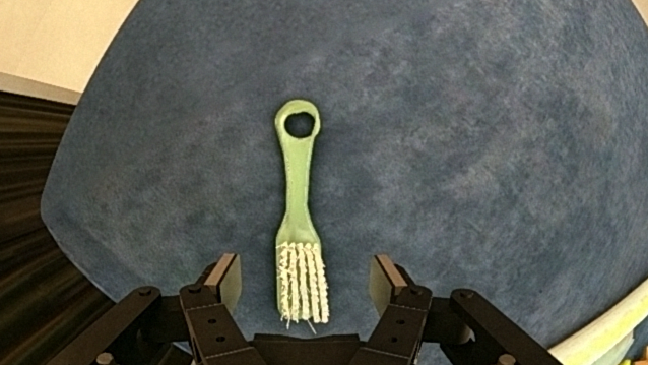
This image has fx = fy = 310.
gripper axis vs the green brush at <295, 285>: inside 0.048m? True or false? Answer: true
How distant is the white paper roll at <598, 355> from the gripper fingertips (m)? Leave out the unit. Answer: 0.379
would 0.046m of forward travel leave the gripper short of the surface at <420, 360>
True or false? Answer: true
so is the surface at <469, 131> left of the tool tip or what
True or false? Answer: false
what's the forward distance to the green brush from the fingertips along the approach axis
Give it in m. Leave out the unit. Answer: 0.048
Is the surface at <343, 134> on the left or right of the gripper as seen in the photo? Answer: right
From the wrist cam's point of view, where is the surface at <420, 360> relative to the gripper's aim, horizontally and vertically (m)? Answer: right 0.104; down 0.129
how far do I still have to push forward to be even with the surface at <343, 134>
Give it in m. Leave out the unit. Answer: 0.071
